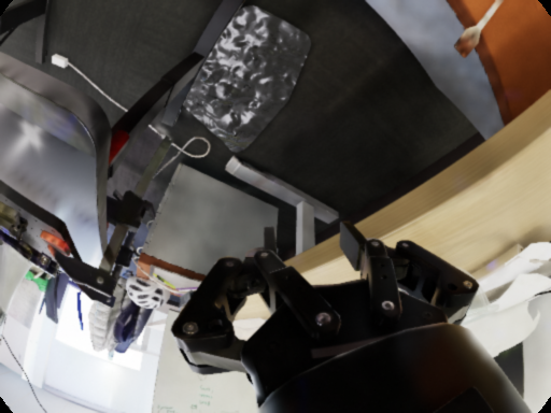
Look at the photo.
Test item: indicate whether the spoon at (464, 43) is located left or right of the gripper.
Going by the photo, right.
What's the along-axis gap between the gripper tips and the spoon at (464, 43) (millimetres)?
Something like 28mm.
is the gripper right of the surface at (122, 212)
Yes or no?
Yes.
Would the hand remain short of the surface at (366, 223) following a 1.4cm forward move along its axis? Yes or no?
Yes.
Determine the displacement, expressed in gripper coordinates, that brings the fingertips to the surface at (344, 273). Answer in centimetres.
Shift 5.7cm right, 7.5cm down and 4.5cm forward.
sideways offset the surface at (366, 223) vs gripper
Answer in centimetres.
Something like 6.1cm right.
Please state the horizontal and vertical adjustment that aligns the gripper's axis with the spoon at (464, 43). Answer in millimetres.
It's 185mm right and 198mm up.
